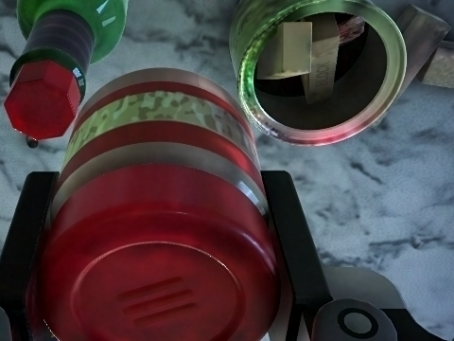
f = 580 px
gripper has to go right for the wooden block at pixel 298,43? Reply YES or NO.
YES
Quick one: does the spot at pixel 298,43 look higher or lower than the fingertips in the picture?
Higher
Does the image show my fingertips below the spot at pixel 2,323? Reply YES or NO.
NO
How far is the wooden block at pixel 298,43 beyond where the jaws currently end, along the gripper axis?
Around 6.5in
